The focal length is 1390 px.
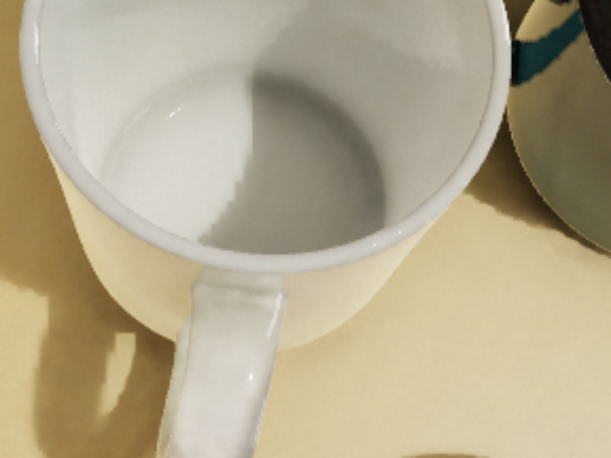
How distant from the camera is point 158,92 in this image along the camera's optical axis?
0.38m

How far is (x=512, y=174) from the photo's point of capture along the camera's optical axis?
38.9 cm

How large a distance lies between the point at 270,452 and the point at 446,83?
119 millimetres

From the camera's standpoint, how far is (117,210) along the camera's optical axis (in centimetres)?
25.0

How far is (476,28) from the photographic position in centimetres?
27.4

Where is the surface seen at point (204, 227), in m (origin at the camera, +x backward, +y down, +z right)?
(-0.375, 0.000, -0.027)

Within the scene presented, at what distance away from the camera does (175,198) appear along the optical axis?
37.6 cm

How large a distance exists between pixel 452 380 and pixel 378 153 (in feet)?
0.21

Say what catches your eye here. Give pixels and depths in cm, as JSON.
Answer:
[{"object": "tall white mug", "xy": [238, 66], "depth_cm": 37.9}]

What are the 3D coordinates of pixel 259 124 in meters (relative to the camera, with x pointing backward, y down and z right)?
(-0.384, -0.029, -0.013)

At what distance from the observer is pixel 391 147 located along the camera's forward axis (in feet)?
1.18

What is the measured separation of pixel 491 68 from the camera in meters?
0.26

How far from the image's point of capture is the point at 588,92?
1.041ft
